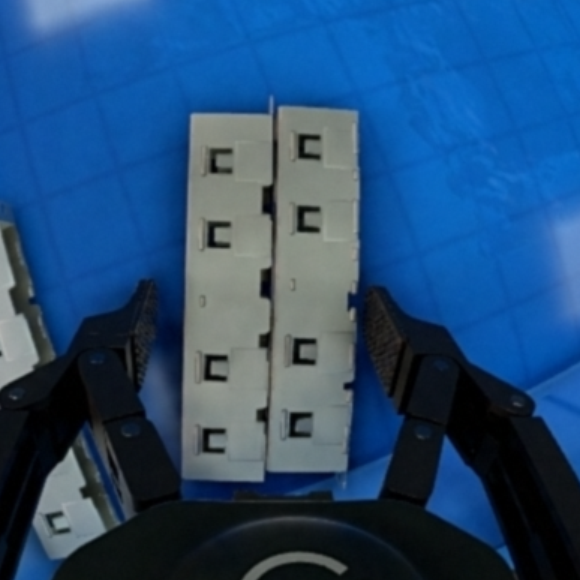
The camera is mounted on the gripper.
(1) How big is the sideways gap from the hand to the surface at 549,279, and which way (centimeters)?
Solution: Right 12.0 cm
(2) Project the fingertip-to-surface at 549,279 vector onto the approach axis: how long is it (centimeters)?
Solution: 0.8 cm
